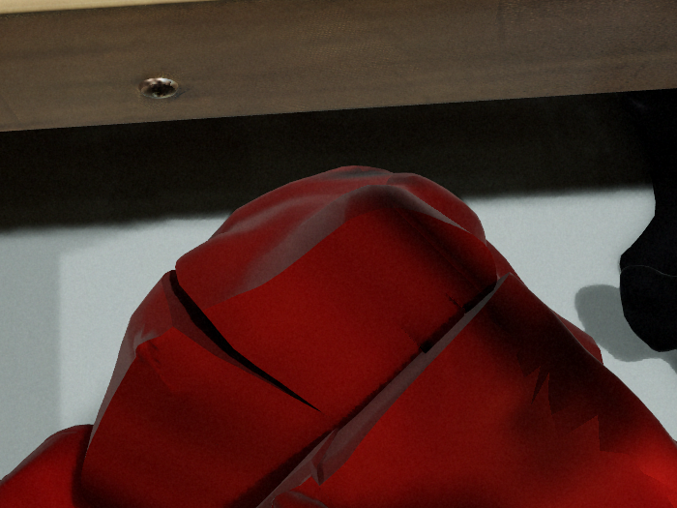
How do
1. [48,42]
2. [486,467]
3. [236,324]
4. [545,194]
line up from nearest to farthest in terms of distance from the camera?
[486,467] → [236,324] → [48,42] → [545,194]

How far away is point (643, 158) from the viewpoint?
0.810 m

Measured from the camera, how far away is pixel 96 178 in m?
0.814

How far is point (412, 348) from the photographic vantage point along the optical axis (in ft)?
0.795

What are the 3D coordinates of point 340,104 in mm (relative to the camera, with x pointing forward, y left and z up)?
(521, -1, 64)

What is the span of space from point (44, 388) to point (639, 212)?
1.310 feet

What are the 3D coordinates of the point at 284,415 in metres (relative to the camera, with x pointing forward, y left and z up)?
(0.243, 0.011, -0.032)

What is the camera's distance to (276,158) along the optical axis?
81.5 cm

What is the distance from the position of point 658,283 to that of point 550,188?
130 mm

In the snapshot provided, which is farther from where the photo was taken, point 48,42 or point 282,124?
point 282,124

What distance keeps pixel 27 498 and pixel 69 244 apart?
0.526 meters

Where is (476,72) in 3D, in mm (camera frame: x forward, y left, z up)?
(496, -56, 74)

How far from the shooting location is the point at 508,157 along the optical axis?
2.664 ft

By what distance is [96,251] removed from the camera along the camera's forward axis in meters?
0.800

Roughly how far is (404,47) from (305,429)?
255mm

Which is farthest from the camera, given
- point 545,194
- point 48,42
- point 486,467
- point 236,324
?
point 545,194

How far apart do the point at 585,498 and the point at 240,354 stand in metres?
0.071

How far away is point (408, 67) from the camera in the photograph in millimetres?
488

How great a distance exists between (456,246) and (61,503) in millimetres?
119

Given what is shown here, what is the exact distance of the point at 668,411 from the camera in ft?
2.507

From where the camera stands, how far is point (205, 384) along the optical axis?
9.22 inches

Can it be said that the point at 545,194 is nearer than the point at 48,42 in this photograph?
No

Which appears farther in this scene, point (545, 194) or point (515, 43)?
point (545, 194)
